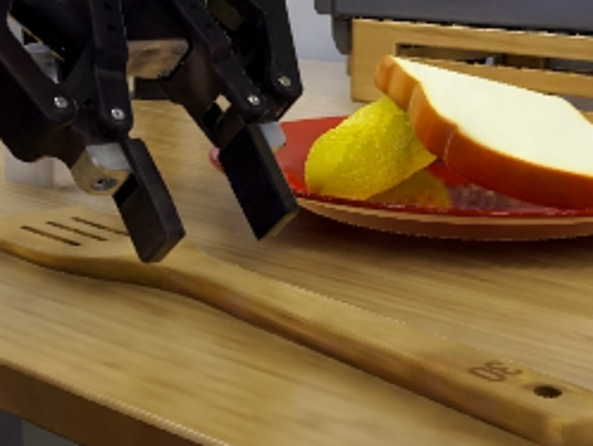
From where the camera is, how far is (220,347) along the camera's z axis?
35.3 cm

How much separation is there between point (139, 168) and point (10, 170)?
233 millimetres

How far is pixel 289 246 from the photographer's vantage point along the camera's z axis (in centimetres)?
47.0

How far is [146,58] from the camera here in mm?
410

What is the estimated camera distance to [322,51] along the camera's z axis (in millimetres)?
1279

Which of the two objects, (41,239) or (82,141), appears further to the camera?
(41,239)

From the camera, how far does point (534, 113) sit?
1.832ft

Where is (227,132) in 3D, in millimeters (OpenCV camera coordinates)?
(-25, -33, 417)

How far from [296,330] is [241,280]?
42mm

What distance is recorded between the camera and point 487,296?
40.4cm

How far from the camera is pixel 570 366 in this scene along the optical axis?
1.104 feet

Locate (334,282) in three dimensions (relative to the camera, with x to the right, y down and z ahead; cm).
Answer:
(1.4, 2.2, 42.1)

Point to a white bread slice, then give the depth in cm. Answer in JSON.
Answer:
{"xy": [525, 165], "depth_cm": 47.6}

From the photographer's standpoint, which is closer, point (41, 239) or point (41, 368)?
point (41, 368)

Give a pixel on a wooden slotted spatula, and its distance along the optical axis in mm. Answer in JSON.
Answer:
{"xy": [506, 385], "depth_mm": 295}

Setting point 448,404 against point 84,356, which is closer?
point 448,404

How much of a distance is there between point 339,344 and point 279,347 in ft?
0.080

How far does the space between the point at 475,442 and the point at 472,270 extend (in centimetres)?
16.0

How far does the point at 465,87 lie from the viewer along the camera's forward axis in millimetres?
567
